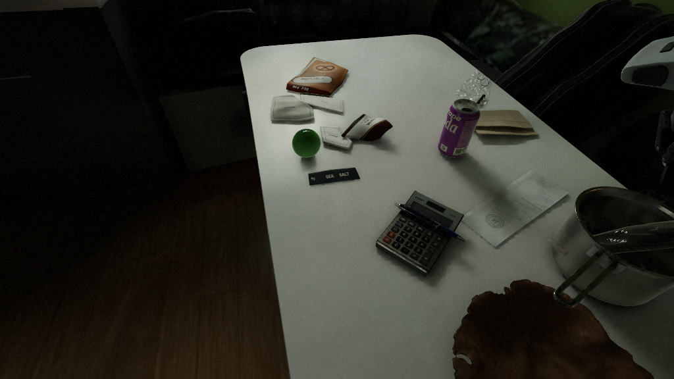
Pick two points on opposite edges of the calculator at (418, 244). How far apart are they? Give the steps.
Physical size ≈ 10.2 cm
Opposite edges: (387, 226), (438, 257)
Size in the image = √((438 - 387)² + (257 - 226)²) = 60 px
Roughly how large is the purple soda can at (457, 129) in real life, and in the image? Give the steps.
Physical size ≈ 13.1 cm
Opposite edges: (449, 156), (468, 99)
Size in the image = √((468 - 449)² + (156 - 99)²) = 60 px
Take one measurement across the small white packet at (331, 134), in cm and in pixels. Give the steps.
Physical size ≈ 7.3 cm
Opposite edges: (321, 132), (349, 139)
Size in the image = √((349 - 321)² + (139 - 132)²) = 29 px
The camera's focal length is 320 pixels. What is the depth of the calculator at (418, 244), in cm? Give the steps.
Distance from the camera = focal length · physical size / size in the image = 320 · 10.2 / 60 = 54.4 cm
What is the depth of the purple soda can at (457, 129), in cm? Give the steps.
Distance from the camera = focal length · physical size / size in the image = 320 · 13.1 / 60 = 69.9 cm
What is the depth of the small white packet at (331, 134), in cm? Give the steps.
Distance from the camera = focal length · physical size / size in the image = 320 · 7.3 / 29 = 80.6 cm
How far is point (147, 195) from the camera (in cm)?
164.2
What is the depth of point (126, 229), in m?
1.484
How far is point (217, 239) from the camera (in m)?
1.458
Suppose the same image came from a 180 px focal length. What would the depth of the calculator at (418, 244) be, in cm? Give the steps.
Distance from the camera = focal length · physical size / size in the image = 180 · 10.2 / 60 = 30.6 cm
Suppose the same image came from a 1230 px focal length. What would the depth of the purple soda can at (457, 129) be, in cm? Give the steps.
Distance from the camera = focal length · physical size / size in the image = 1230 · 13.1 / 60 = 268.6 cm
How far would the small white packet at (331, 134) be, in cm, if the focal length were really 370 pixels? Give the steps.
Distance from the camera = focal length · physical size / size in the image = 370 · 7.3 / 29 = 93.1 cm
